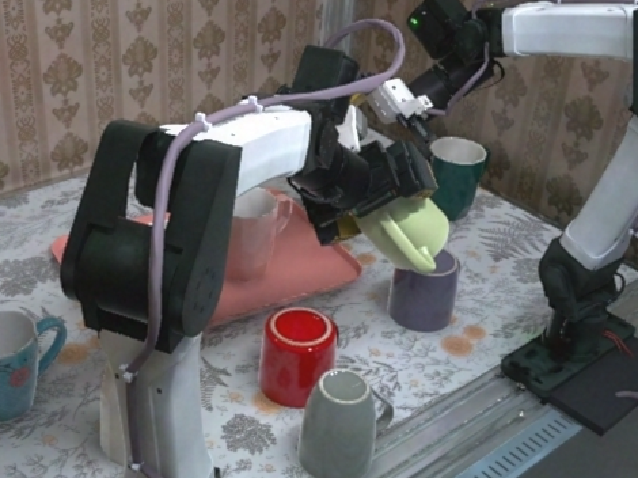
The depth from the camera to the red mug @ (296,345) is 101 cm.
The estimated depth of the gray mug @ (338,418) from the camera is 92 cm.
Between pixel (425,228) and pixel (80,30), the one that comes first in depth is pixel (425,228).
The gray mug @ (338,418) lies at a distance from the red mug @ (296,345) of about 12 cm.
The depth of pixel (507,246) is 137 cm.
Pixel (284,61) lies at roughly 170 cm from the camera.
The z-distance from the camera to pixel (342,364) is 112 cm.
